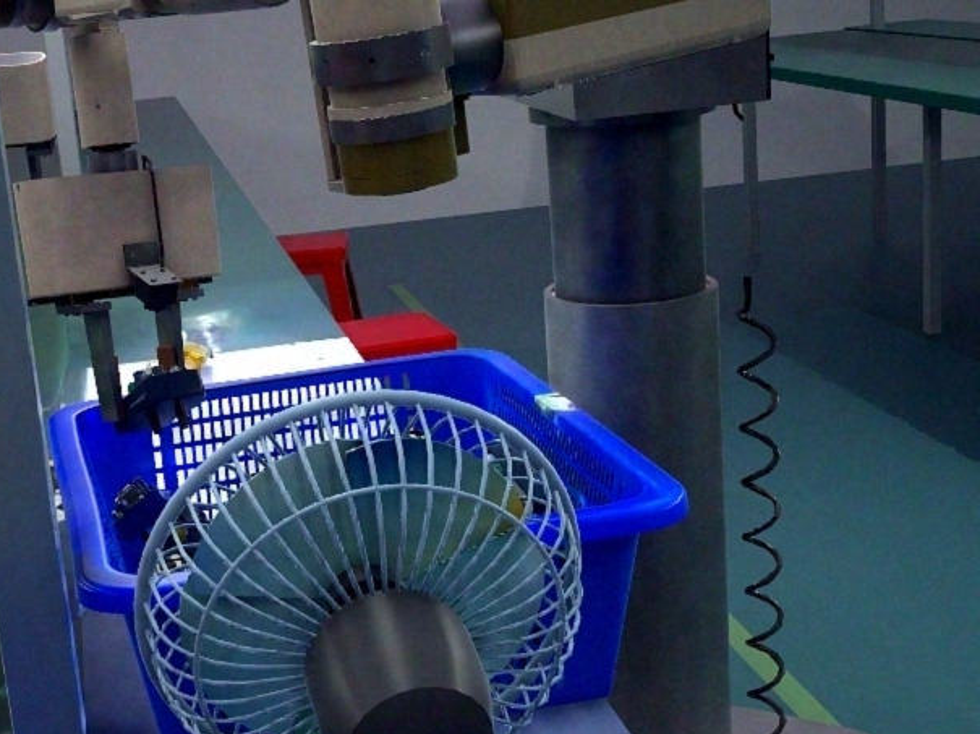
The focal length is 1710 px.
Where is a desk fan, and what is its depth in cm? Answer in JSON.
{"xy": [383, 600], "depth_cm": 84.6}
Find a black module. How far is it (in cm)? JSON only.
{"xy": [172, 402], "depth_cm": 122.1}
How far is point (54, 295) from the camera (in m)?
1.205
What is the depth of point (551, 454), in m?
1.271
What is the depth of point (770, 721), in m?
1.948
